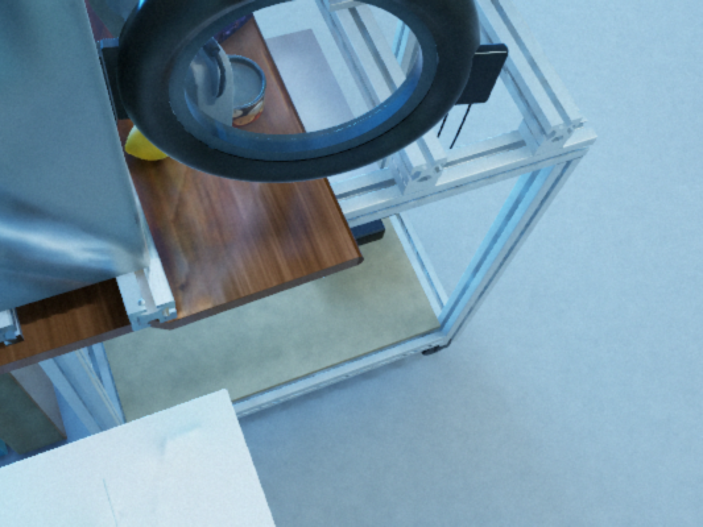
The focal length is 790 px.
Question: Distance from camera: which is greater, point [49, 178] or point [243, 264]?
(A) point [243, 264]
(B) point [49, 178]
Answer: (A)

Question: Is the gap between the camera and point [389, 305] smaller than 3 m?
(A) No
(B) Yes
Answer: (B)

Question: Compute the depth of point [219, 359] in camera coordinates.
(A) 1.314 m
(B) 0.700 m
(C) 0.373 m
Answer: (A)

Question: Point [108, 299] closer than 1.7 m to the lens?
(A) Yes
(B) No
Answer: (A)

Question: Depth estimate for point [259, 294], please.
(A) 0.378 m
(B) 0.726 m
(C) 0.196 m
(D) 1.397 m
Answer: (B)

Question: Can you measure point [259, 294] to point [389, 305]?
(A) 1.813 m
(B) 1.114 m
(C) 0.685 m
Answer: (C)

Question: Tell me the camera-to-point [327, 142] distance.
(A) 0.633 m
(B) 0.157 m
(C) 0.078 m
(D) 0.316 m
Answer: (A)

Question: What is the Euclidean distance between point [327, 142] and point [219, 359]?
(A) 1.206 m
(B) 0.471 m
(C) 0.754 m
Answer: (C)

